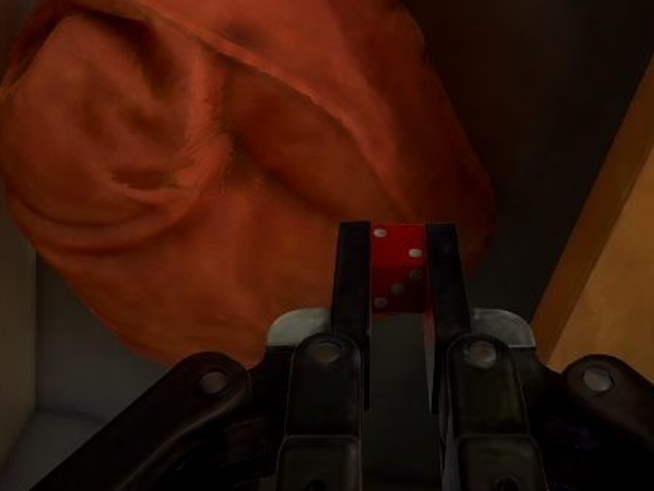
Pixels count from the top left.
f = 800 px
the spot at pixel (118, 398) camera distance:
62.2 cm.
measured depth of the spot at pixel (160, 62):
28.5 cm.
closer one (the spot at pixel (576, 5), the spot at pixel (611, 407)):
The spot at pixel (611, 407).
